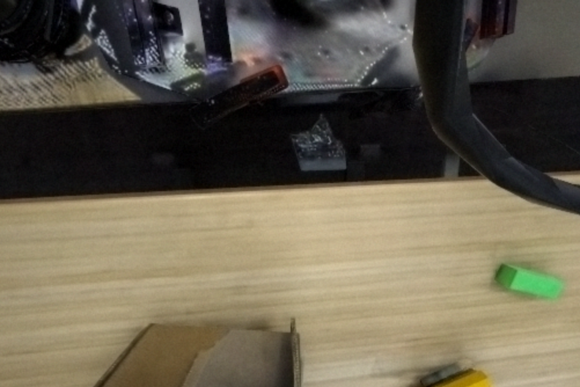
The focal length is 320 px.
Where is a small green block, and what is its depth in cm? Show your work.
Location: (530, 279)
Edges: (496, 273), (560, 289)
Apparent span = √((560 - 496)² + (289 - 273)²) = 66 px
Physical span ≈ 5.2 cm
Distance = focal length × physical span / apparent span = 320 × 5.2 / 66 = 25.2 cm
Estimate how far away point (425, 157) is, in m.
1.213
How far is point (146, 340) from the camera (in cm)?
20.4
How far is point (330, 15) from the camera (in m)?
0.311
